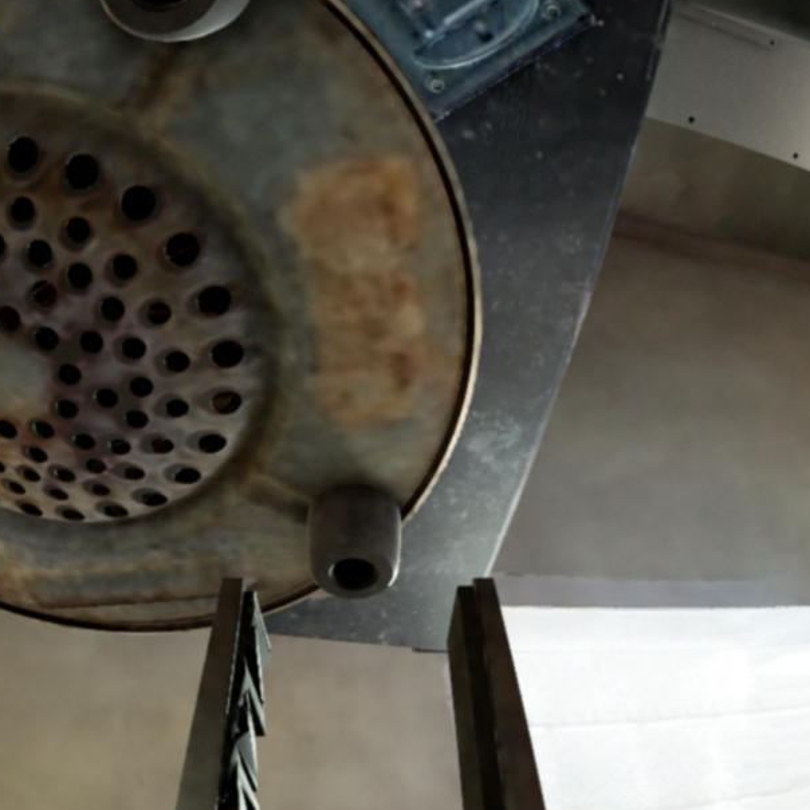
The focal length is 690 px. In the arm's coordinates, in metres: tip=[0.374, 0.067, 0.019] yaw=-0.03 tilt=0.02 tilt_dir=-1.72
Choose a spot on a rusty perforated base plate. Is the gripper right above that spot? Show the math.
Rusty perforated base plate: at (31, 56)
Going straight down, the gripper lands at: (357, 538)
Gap right in the picture ≈ -0.053 m
Gap up in the picture ≈ 0.097 m
Picture right, in the arm's axes = (cos(yaw), sin(yaw)) = (cos(-0.03), sin(-0.03)) = (1.000, -0.030)
Picture up, in the arm's axes = (-sin(yaw), cos(yaw)) = (0.030, 1.000)
Move = gap right * picture right + gap up * picture up = -0.053 * (1.000, -0.030) + 0.097 * (0.030, 1.000) = (-0.050, 0.099) m
Goal = tip + move = (0.374, 0.067) + (-0.050, 0.099) = (0.324, 0.166) m
Length of the move = sqrt((-0.050)^2 + 0.099^2) = 0.111 m
Lined up (within 0.02 m)? 0.111 >= 0.02, so no
